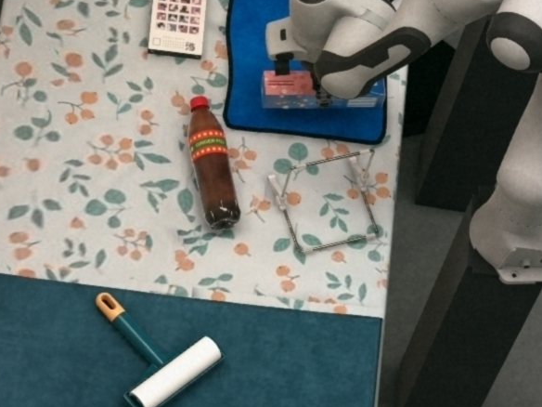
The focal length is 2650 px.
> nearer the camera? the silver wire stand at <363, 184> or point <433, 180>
The silver wire stand at <363, 184> sits closer.
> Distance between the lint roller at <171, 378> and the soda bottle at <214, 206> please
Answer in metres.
About 0.32 m, straight-line.
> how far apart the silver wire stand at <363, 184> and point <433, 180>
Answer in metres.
Around 0.77 m.
